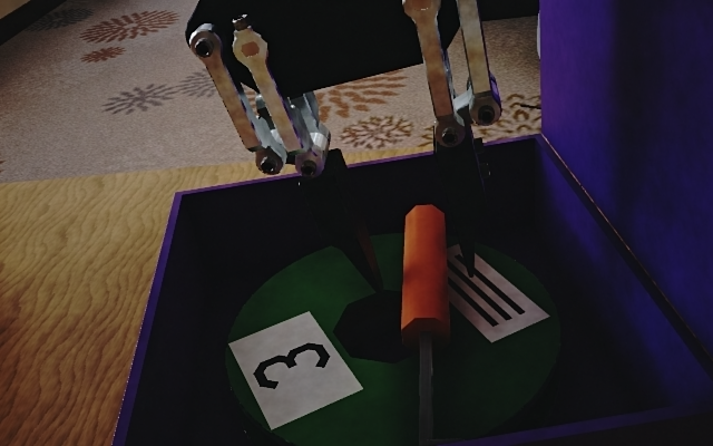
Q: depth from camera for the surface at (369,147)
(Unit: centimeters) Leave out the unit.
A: 198
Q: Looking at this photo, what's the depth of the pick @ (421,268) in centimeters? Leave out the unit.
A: 27
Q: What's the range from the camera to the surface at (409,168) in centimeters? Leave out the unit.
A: 33
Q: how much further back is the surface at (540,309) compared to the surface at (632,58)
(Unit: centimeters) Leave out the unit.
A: 5
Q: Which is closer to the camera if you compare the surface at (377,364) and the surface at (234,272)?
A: surface at (377,364)
